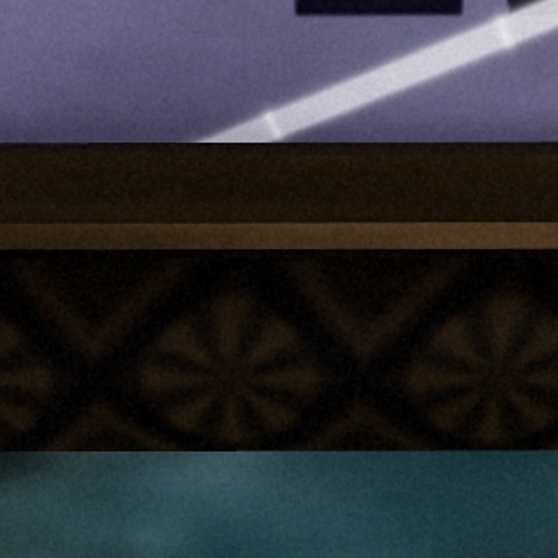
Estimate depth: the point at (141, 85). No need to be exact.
about 8 centimetres
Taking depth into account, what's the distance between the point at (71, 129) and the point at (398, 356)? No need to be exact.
about 3 centimetres
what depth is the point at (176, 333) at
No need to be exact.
about 8 centimetres
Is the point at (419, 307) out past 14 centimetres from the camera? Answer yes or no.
no
